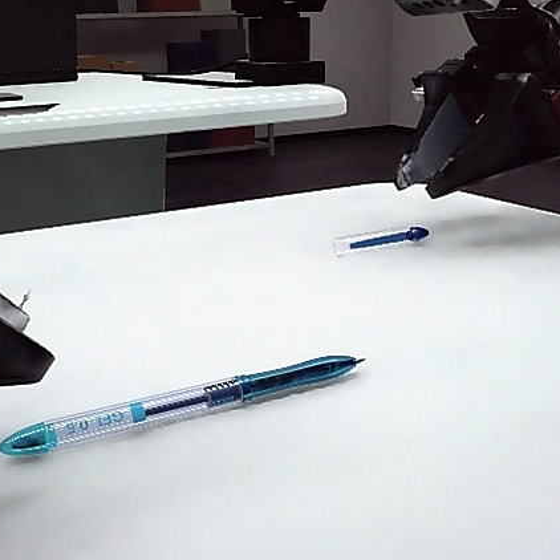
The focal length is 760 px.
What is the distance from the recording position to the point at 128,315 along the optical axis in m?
0.369

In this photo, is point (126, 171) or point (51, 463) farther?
point (126, 171)

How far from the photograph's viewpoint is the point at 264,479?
0.759ft

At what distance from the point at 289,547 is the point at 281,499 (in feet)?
0.071

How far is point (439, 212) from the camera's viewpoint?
562 mm

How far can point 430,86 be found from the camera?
505mm

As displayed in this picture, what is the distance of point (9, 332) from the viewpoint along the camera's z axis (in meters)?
0.207

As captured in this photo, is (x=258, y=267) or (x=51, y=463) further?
(x=258, y=267)

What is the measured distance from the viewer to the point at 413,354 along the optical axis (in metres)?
0.319

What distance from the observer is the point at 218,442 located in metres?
0.253

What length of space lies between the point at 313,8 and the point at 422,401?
559 millimetres

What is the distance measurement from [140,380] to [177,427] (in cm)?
4.3

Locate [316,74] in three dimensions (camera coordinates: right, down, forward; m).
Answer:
(0.035, -0.200, 0.742)

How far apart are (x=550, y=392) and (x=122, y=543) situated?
165 mm

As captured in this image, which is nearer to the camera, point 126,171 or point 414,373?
point 414,373

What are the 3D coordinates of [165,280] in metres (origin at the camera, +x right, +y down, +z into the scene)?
(-0.064, 0.000, 0.421)

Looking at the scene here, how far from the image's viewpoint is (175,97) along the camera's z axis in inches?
25.84

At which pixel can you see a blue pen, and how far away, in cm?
[60,429], 24.4 cm
